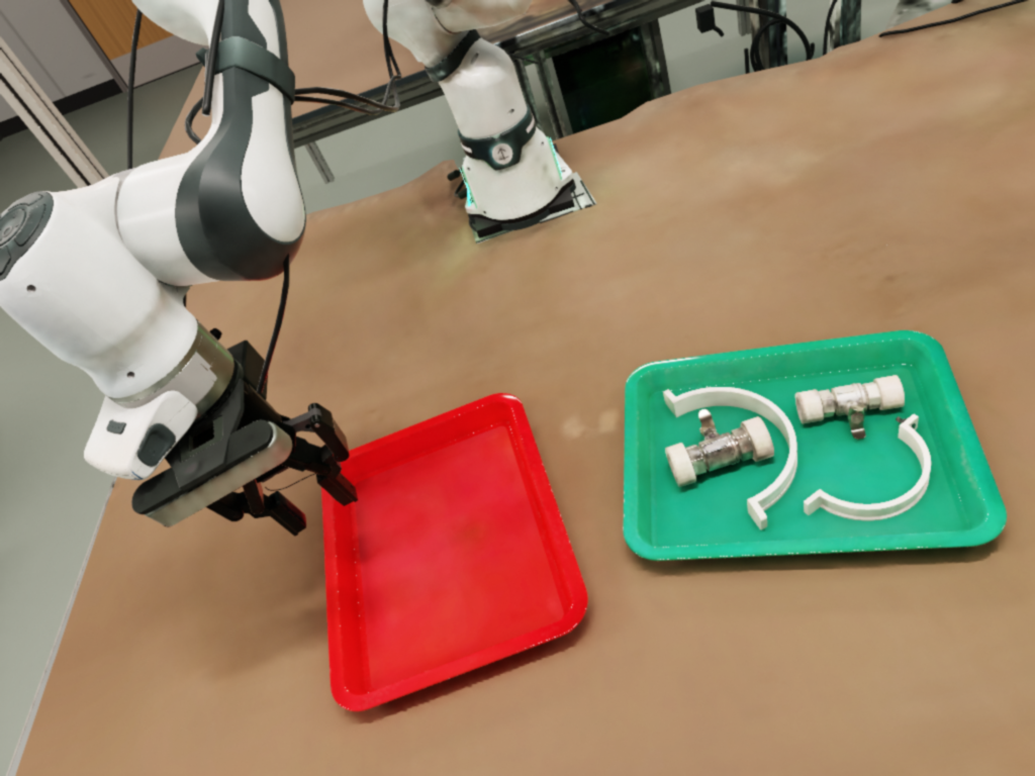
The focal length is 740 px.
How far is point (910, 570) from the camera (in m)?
0.66
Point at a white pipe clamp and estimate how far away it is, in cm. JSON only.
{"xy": [907, 500], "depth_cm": 68.1}
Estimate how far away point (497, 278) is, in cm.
113.9
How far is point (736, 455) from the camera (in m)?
0.76
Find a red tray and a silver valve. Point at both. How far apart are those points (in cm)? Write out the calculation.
Red tray: at (480, 562), depth ≈ 79.5 cm
Silver valve: at (685, 459), depth ≈ 75.7 cm
Difference in the image plane ≈ 24.1 cm
Depth difference = 79.5 − 75.7 = 3.8 cm
Distance = √(difference in the image plane² + depth difference²) = √(24.1² + 3.8²) = 24.4 cm
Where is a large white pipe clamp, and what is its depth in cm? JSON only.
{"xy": [704, 397], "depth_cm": 83.4}
